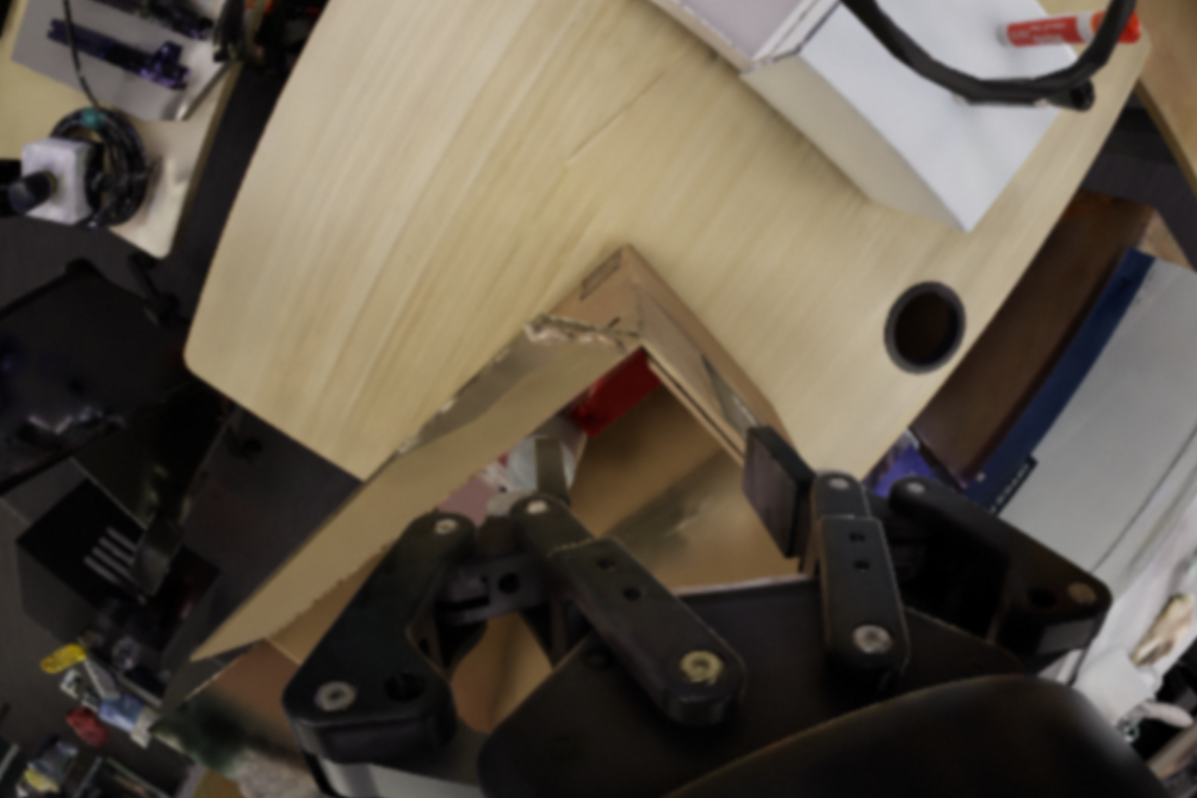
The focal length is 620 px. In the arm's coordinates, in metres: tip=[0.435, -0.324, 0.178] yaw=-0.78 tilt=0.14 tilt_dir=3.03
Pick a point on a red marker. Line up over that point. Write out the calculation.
Red marker: pixel (1053, 35)
Where the gripper would land: (637, 342)
Error right in the picture ≈ 0.240 m
Error up in the picture ≈ 0.170 m
Picture right, in the arm's axes = (cos(yaw), sin(yaw)) = (cos(-0.78), sin(-0.78)) = (0.711, -0.703)
Picture up, in the arm's axes = (-sin(yaw), cos(yaw)) = (0.703, 0.711)
Move = error right × picture right + error up × picture up = 0.240 × (0.711, -0.703) + 0.170 × (0.703, 0.711) = (0.290, -0.048) m
Goal = tip + move = (0.435, -0.324) + (0.290, -0.048) = (0.725, -0.372) m
Distance to move = √(0.290² + (-0.048)²) = 0.294 m
Already lined up (within 0.02 m)? 0.294 ≥ 0.02, so no
